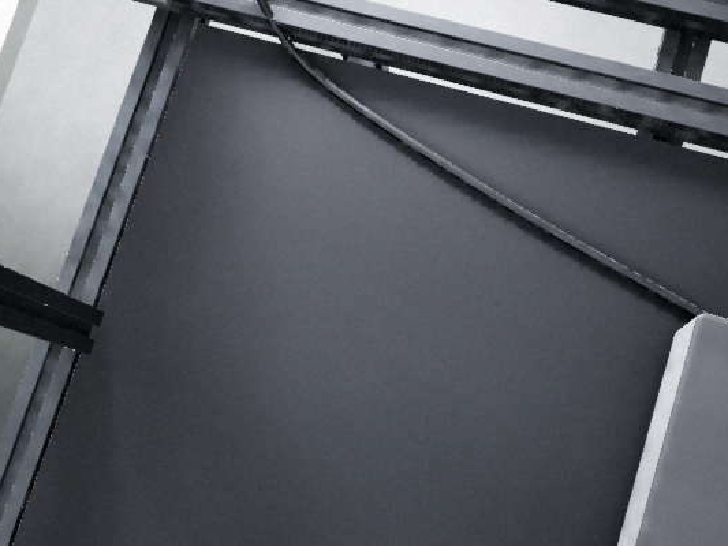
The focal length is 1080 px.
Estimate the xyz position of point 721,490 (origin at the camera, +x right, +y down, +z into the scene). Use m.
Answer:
(0.192, 0.117, 0.582)

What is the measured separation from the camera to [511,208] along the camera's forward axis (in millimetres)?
688

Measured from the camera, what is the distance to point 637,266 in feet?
2.228

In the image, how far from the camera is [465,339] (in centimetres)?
68.2

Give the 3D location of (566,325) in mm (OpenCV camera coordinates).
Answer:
(126, 33, 677)

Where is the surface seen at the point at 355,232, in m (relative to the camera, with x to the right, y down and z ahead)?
(-0.005, -0.026, 0.702)

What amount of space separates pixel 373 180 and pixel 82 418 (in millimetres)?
245

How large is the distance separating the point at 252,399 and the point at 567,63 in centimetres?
29.2

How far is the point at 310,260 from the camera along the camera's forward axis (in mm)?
702

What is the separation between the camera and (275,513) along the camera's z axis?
0.673m

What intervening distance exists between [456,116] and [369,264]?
0.372ft

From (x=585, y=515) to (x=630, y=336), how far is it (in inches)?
4.44

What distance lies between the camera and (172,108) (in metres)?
0.732

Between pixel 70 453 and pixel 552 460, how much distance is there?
307 millimetres

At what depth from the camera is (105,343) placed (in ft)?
2.315

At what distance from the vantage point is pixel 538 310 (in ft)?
2.232

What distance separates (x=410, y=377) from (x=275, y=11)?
256mm

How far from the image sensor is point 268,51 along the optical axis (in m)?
0.733
